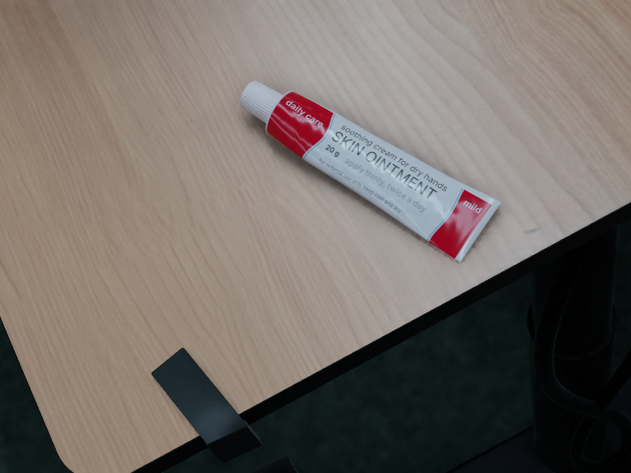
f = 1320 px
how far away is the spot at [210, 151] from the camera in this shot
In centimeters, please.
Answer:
It's roughly 64.0 centimetres from the lens.
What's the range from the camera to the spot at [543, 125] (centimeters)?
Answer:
About 61.6 centimetres from the camera.
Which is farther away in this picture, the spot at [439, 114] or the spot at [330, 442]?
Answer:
The spot at [330, 442].
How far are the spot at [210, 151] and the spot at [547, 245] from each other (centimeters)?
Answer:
~16.9 centimetres
